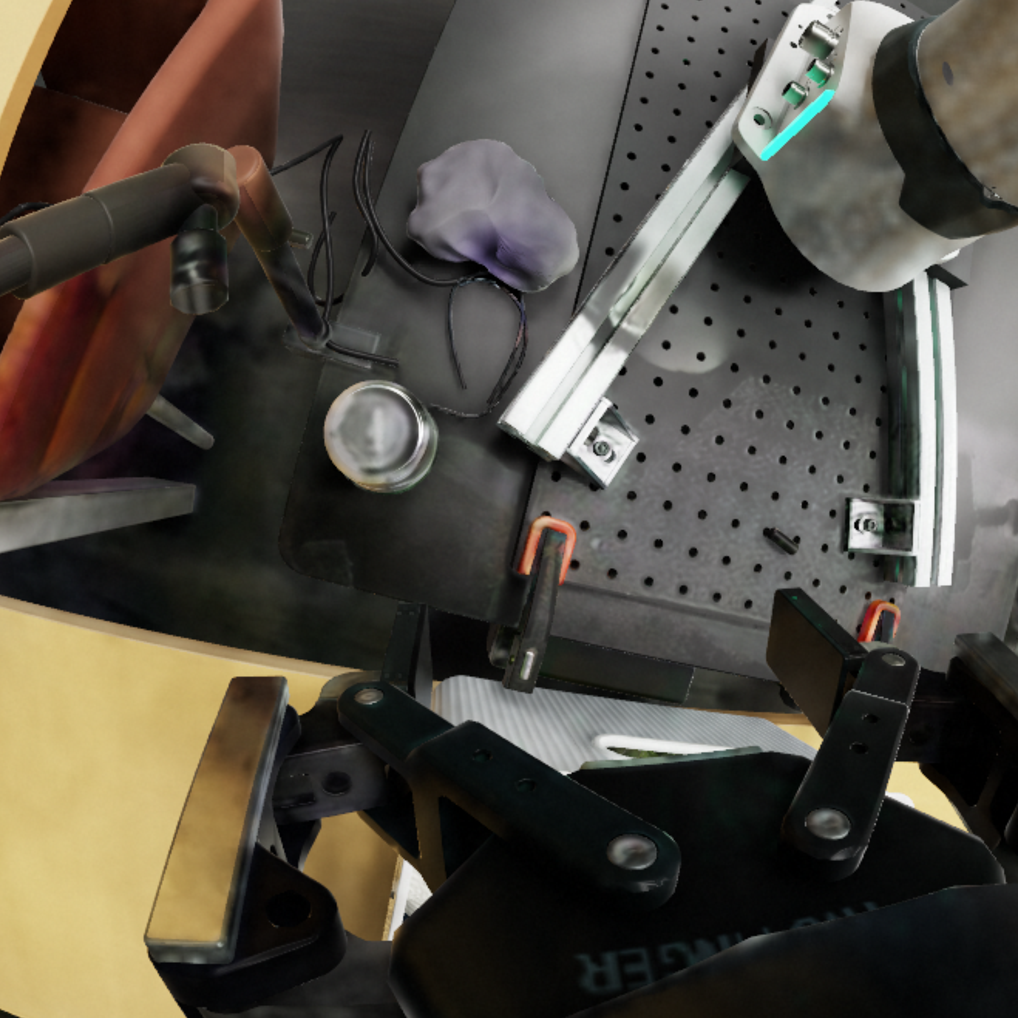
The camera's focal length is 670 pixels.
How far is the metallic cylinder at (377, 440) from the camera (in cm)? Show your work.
Real size ~ 5.1 cm
Opposite edges: (344, 474), (418, 400)
Apparent size = sqrt((418 - 344)**2 + (474 - 400)**2) = 105 px
Distance = focal length * real size / apparent size = 670 * 5.1 / 105 = 32.5 cm
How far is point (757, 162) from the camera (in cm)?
35.5
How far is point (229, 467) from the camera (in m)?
1.125
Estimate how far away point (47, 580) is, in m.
1.091
